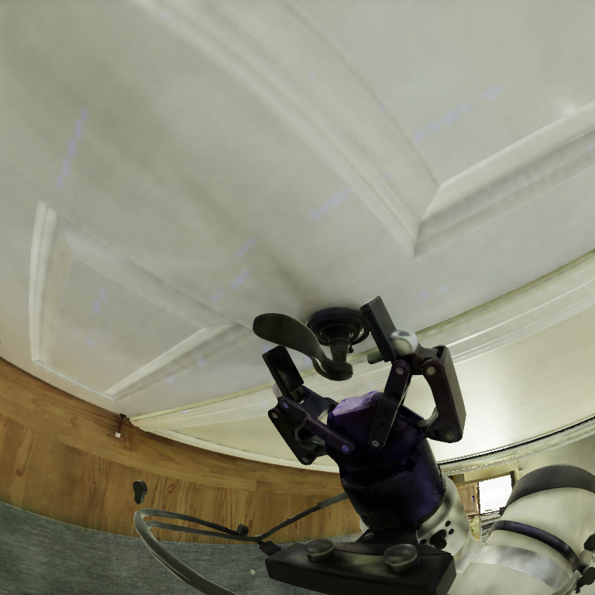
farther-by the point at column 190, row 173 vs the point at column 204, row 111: 3.2 cm
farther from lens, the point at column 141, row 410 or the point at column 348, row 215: the point at column 141, row 410
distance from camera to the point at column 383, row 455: 18.6 cm
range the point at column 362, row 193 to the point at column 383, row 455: 17.8 cm
